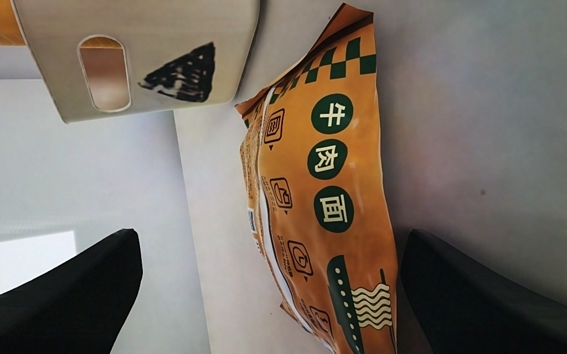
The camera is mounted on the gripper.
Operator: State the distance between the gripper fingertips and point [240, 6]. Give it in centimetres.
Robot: roughly 17.5 centimetres
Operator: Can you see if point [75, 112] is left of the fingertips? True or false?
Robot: True.
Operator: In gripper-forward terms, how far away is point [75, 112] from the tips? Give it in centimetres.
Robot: Roughly 15.6 centimetres ahead of the tips.
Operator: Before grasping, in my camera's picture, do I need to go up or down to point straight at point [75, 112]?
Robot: In the picture, up.
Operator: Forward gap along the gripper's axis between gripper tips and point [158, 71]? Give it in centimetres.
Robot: 15.6 centimetres ahead.
